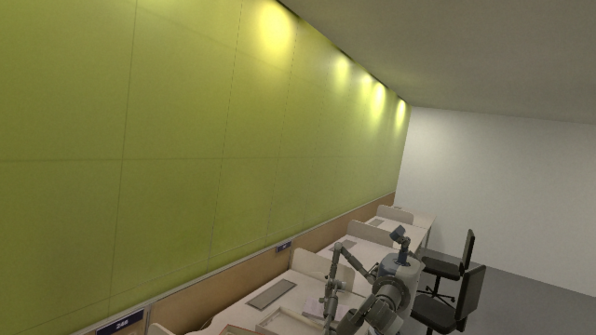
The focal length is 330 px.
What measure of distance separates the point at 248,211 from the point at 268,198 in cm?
23.8

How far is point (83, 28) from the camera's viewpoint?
3.658ft

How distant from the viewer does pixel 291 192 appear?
2660mm

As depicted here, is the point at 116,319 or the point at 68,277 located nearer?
the point at 68,277

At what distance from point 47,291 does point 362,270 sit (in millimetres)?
1775

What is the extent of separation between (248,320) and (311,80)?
1779 millimetres

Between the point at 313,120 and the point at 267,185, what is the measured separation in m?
0.763

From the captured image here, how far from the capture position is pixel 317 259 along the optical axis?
2660 mm

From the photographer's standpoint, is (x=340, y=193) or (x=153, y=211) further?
(x=340, y=193)

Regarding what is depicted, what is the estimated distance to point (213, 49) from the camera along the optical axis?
5.407ft

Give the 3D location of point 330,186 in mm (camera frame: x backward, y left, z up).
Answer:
(-3400, -334, -198)

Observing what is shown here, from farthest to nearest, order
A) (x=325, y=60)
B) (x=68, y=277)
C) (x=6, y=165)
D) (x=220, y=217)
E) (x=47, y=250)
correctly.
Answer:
1. (x=325, y=60)
2. (x=220, y=217)
3. (x=68, y=277)
4. (x=47, y=250)
5. (x=6, y=165)

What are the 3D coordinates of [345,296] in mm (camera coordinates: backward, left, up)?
(-2462, -361, -970)

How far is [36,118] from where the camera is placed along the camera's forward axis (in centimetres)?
104.8

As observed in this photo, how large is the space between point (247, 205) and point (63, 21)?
1.382 meters

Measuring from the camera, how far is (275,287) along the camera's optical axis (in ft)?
7.975

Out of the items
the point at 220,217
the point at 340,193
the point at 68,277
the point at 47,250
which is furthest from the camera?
the point at 340,193

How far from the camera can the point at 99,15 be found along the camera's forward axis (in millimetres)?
1151

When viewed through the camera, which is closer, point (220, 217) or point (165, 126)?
point (165, 126)

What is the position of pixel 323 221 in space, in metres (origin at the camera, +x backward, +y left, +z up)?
(-3.433, -0.268, -0.571)

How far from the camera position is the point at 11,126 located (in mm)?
995

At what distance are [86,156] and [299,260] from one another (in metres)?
1.909

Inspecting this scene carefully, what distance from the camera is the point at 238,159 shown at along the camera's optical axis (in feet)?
6.537
